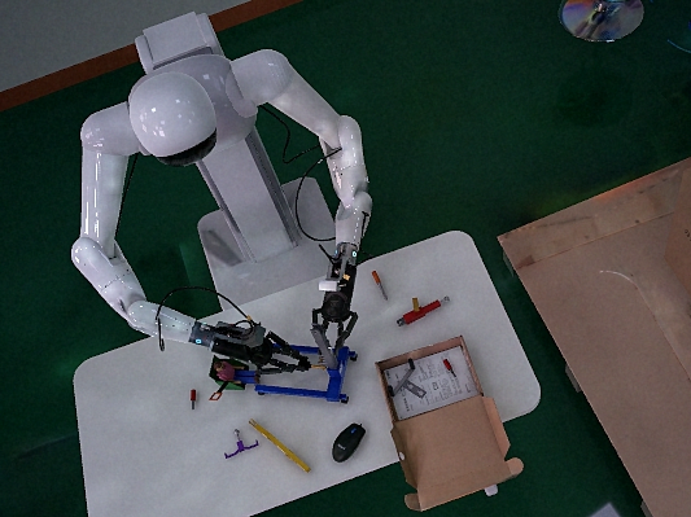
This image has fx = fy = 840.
Q: How long is the brown cardboard box @ column 431, row 450, measured along its longest visible side?
A: About 0.40 m, I think.
Q: Quick check: width of the brown cardboard box @ column 431, row 450?
A: I'd estimate 0.27 m.
